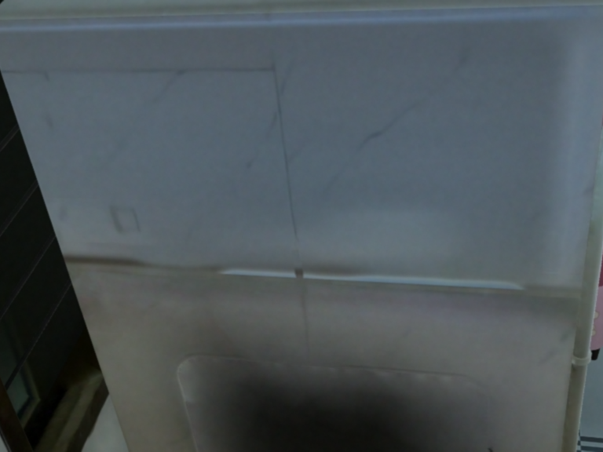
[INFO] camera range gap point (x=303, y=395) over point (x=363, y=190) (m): 0.205
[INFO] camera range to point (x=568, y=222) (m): 0.832
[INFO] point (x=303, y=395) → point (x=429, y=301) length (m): 0.228
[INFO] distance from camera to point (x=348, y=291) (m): 0.940
